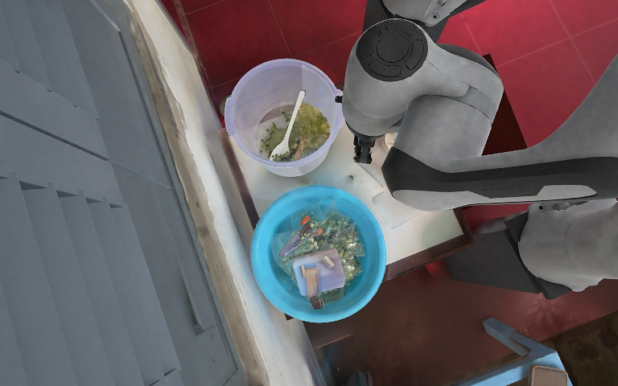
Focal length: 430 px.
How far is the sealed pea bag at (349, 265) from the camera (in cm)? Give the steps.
True span ≈ 4.5 cm
Edge pixels: (345, 254), (354, 277)
Apparent span = √((354 − 345)² + (277 − 254)²) = 25 px
Depth = focal length × true span ÷ apparent span = 430 × 4.5 ÷ 25 = 77.4 cm
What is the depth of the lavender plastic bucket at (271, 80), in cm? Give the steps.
True span ≈ 20.2 cm
Edge pixels: (238, 82), (331, 144)
Apparent span = √((331 − 238)² + (144 − 82)²) = 112 px
Depth = focal length × true span ÷ apparent span = 430 × 20.2 ÷ 112 = 77.6 cm
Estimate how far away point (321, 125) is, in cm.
89.3
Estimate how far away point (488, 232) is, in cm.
96.4
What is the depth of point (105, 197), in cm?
43.0
